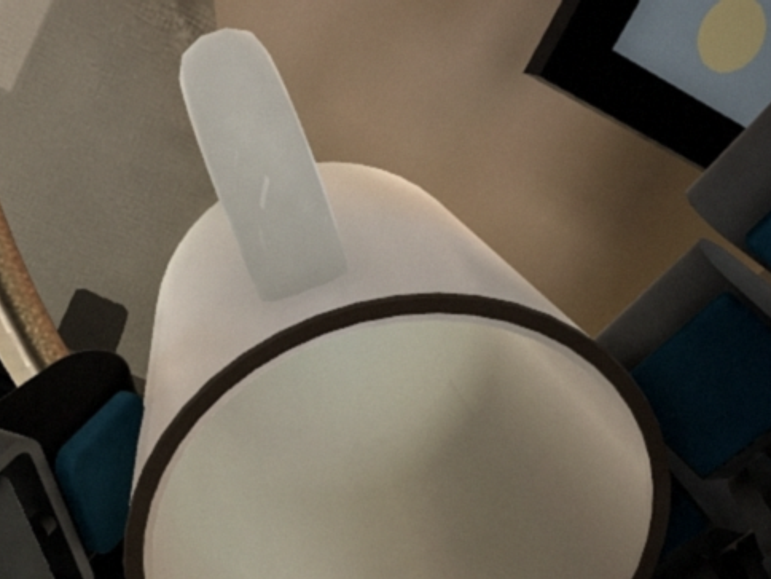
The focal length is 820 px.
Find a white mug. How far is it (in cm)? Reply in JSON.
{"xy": [306, 496], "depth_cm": 19.0}
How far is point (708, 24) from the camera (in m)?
0.229
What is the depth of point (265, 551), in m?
0.166
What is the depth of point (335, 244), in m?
0.109
